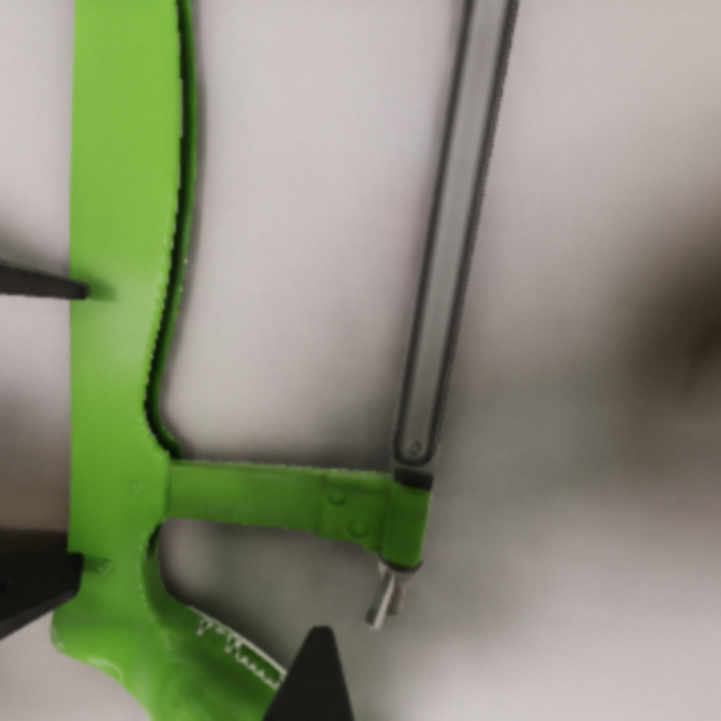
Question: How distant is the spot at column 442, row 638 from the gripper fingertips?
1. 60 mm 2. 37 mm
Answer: 1

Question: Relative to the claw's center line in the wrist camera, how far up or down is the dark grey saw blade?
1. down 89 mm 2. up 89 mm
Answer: 2

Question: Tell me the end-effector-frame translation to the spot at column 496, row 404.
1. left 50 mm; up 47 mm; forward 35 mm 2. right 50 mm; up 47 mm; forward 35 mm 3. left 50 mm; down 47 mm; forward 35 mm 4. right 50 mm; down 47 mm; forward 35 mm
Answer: 2

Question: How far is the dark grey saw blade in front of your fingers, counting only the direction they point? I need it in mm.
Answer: 16 mm

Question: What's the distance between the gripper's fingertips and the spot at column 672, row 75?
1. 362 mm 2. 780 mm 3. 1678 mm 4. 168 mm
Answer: 4

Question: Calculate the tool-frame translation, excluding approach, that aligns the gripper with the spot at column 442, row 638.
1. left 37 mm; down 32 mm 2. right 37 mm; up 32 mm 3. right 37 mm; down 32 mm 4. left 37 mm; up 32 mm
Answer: 3

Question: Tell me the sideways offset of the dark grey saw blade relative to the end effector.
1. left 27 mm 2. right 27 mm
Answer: 2

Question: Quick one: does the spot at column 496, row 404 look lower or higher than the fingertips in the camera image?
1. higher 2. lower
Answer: 1

